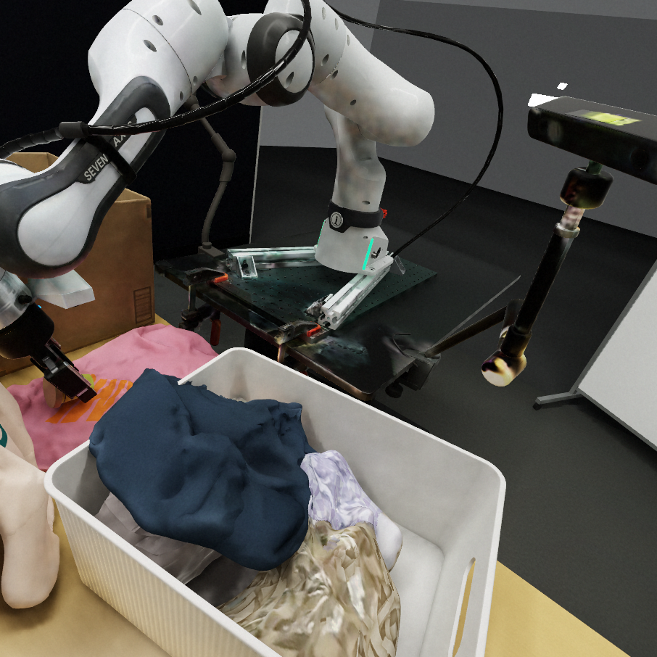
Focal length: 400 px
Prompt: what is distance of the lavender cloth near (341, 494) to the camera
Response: 0.463 meters

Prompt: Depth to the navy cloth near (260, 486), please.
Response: 0.383 meters

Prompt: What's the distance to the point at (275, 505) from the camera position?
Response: 0.368 meters

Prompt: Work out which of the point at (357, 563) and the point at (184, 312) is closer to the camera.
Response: The point at (357, 563)

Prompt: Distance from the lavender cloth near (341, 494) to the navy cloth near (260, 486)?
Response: 0.120 meters

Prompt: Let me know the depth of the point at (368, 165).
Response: 0.872 meters

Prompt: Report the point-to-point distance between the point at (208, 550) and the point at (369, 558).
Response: 0.171 meters

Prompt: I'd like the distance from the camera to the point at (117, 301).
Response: 0.768 meters

